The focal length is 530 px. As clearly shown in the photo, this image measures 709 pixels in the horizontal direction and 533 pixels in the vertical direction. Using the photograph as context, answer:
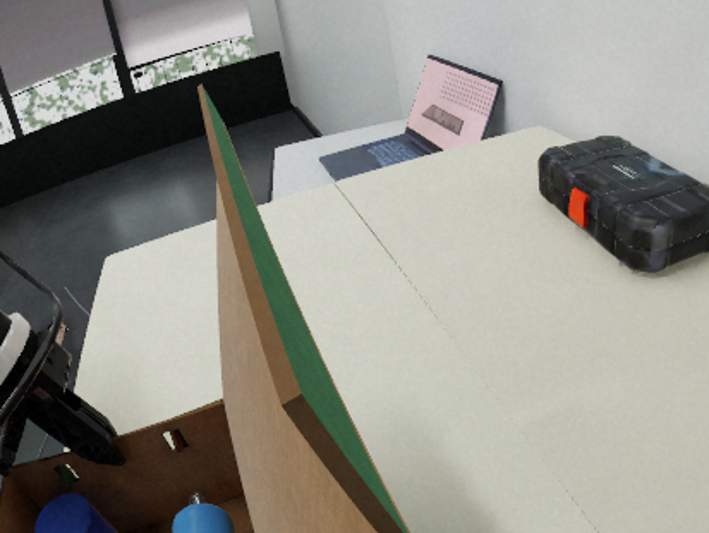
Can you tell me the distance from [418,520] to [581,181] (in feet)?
1.411

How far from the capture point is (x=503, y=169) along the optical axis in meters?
0.796

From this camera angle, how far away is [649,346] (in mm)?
423

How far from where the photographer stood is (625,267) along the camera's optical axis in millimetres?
526

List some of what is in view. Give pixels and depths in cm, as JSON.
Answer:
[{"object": "black hard case", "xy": [620, 174], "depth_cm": 57.1}]

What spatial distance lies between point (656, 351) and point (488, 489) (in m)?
0.204

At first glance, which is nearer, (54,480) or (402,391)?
(54,480)

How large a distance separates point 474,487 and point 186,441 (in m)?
0.207

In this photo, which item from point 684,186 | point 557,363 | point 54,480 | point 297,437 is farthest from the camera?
point 684,186

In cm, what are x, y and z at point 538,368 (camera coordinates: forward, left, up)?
(43.9, -16.0, -9.1)

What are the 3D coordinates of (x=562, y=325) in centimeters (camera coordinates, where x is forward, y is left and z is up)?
(47.6, -19.8, -5.9)

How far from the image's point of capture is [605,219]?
1.756ft

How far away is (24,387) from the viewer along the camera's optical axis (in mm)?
213

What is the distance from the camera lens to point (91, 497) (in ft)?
1.117

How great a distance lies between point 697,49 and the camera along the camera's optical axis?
0.526 metres

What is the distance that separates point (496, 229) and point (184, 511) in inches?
19.38

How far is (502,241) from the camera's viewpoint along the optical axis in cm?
62.3

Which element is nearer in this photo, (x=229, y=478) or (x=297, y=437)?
(x=297, y=437)
